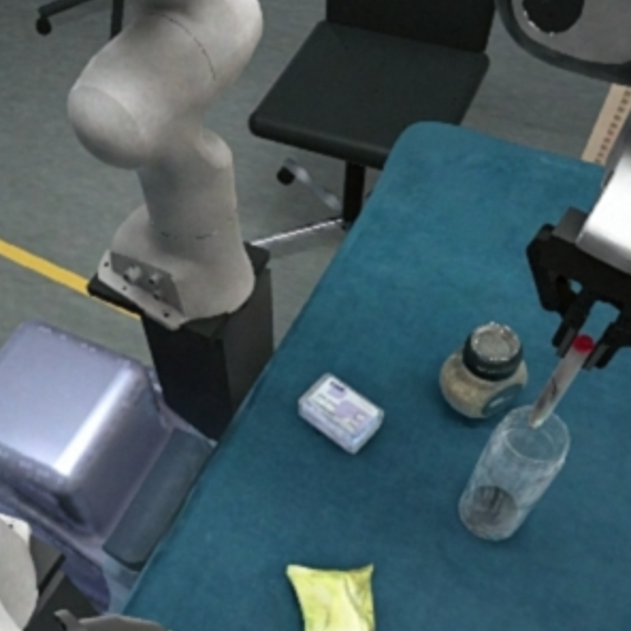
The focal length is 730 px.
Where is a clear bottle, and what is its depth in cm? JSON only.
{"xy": [504, 489], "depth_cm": 69.3}
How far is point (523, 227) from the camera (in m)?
1.039
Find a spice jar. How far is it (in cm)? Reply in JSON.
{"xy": [461, 397], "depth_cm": 83.7}
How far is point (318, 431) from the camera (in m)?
0.888
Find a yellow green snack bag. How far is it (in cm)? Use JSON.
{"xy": [344, 595], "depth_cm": 74.8}
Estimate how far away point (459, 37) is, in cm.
166.7
